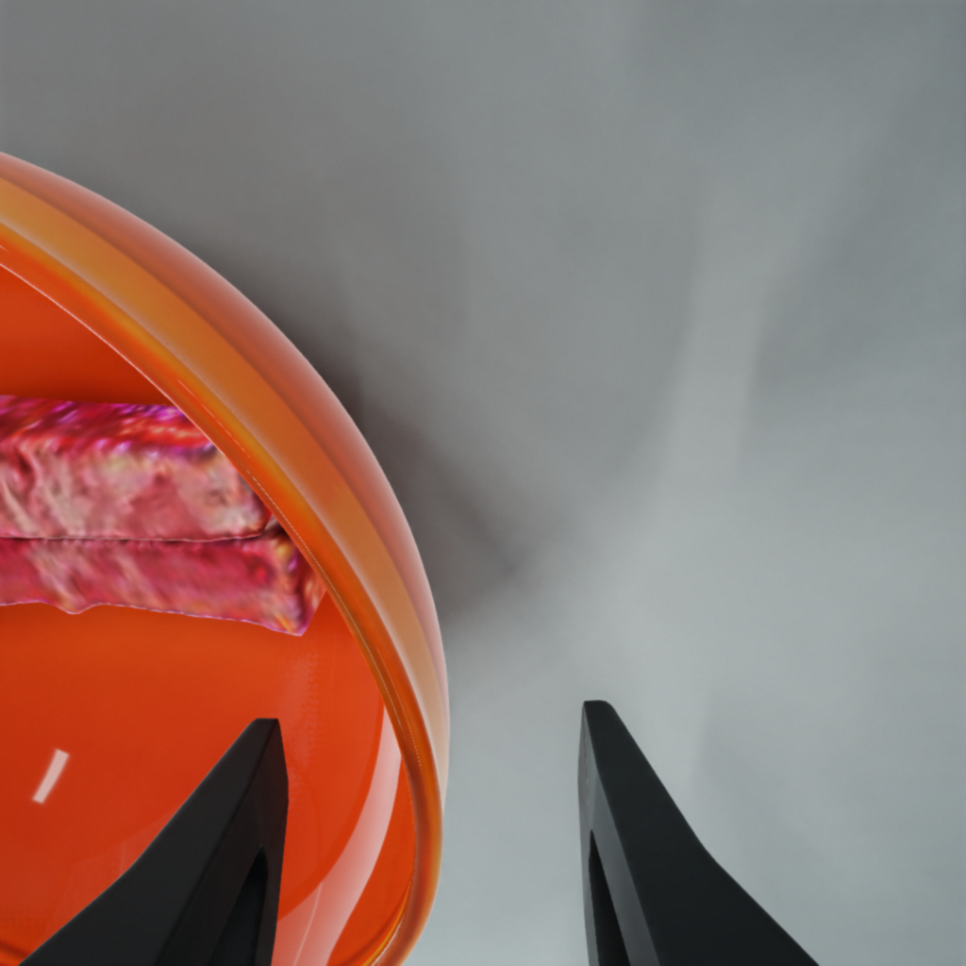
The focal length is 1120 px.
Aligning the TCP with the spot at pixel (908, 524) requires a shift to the right.
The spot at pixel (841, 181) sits 8.4 cm from the gripper's fingertips.
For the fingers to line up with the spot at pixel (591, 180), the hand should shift 2.0 cm right.
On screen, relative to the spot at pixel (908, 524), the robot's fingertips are lower.
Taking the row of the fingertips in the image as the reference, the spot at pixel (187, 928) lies below it.
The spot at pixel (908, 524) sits 15.4 cm from the camera.
